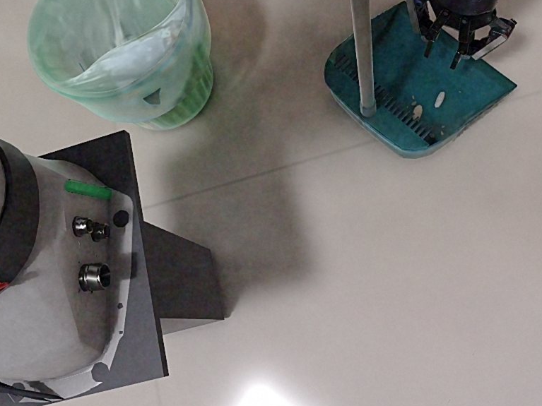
Query: how much further is the spot at pixel 362,405 than the long handled dustpan at 372,66 from the cam
(A) 24.4 centimeters
(B) 15.4 centimeters
(C) 38.5 centimeters
(D) 60.9 centimeters
Result: B
Query: Work out how far the green bin at 124,82 is from the camera's viewpoint.
(A) 41.5 centimeters
(B) 126.6 centimeters
(C) 72.5 centimeters
(D) 221.0 centimeters
Result: C
Query: Distance from camera to the spot at pixel 161,352: does it exceed 40 centimeters?
(A) Yes
(B) No
Result: A
